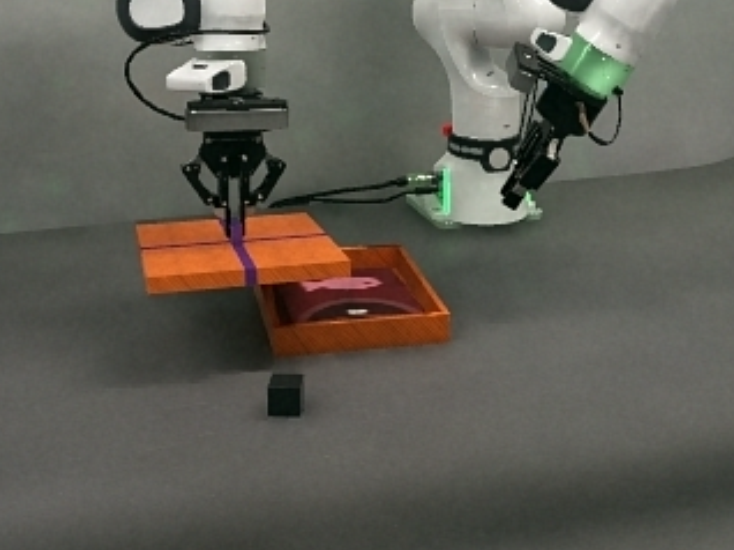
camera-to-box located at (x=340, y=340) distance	5.1 ft
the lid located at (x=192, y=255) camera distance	4.9 ft
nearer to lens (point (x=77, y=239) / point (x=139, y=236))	point (x=139, y=236)
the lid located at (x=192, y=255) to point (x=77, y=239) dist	1.8 ft
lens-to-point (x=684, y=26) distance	7.5 ft
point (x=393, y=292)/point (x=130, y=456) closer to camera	point (x=130, y=456)
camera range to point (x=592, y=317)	5.4 ft
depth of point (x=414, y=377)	4.9 ft
